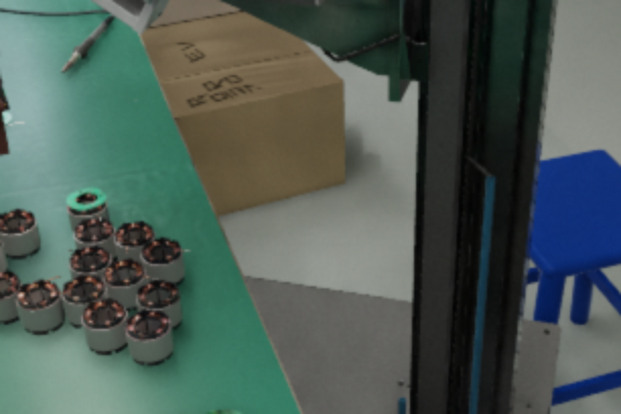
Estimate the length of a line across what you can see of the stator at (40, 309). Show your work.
True size ≈ 5.7 cm
Endpoints: (37, 280), (44, 334)
Apparent size = √((44 - 37)² + (334 - 280)²) = 54 px
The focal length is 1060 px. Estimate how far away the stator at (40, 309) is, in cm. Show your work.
Distance from the camera = focal length · true size / apparent size = 1060 · 5.7 / 54 = 111.9 cm
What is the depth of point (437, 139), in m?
1.100
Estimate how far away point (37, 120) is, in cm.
144.2
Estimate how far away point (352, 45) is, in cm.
106.2
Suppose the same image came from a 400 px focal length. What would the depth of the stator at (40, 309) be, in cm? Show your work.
Distance from the camera = focal length · true size / apparent size = 400 · 5.7 / 54 = 42.2 cm
